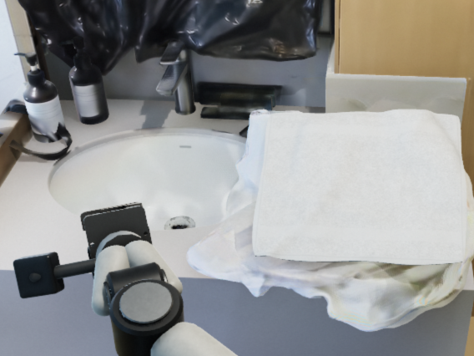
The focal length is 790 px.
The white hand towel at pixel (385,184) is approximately 0.32 meters in width.
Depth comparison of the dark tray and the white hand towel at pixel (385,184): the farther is the dark tray.
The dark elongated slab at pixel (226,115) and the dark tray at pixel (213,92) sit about 0.07 meters from each other.
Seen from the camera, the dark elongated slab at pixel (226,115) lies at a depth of 1.59 meters.
